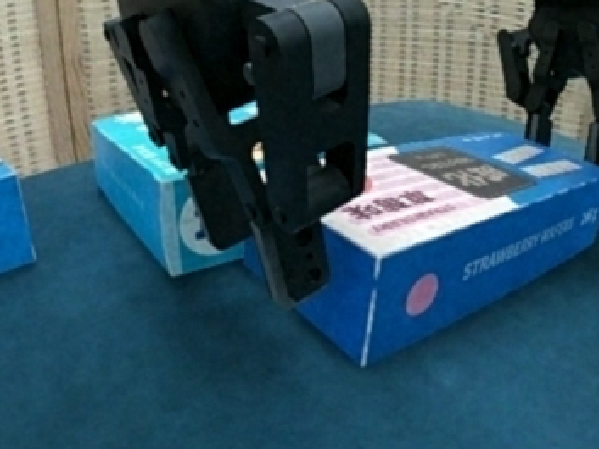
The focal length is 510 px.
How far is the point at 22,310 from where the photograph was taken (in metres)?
0.211

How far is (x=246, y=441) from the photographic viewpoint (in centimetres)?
15.3

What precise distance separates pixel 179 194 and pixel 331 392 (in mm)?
115

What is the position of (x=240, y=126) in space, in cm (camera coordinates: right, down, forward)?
(-1.6, -2.7, 13.8)

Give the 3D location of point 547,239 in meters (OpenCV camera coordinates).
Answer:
(0.131, 0.006, 0.246)

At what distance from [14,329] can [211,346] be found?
92mm

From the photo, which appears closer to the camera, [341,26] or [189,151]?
[341,26]

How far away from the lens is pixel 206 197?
0.200 m

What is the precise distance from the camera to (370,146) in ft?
0.942

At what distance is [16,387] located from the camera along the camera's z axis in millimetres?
165

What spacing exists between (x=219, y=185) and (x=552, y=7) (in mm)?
290

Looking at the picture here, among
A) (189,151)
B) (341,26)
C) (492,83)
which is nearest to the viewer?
(341,26)

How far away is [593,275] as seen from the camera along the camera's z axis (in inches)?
10.31

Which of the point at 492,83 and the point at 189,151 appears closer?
the point at 189,151

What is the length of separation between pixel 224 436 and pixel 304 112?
108 millimetres

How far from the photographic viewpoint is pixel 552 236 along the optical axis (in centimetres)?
24.9

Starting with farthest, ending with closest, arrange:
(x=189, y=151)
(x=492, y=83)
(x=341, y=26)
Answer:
(x=492, y=83) > (x=189, y=151) > (x=341, y=26)

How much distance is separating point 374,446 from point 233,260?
0.136m

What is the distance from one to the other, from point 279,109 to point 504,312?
17.1cm

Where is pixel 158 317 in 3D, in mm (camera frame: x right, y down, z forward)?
(-62, 41, 213)

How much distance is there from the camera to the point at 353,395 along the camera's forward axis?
175 millimetres

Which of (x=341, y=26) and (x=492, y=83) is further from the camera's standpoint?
(x=492, y=83)

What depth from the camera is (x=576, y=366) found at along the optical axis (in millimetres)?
190
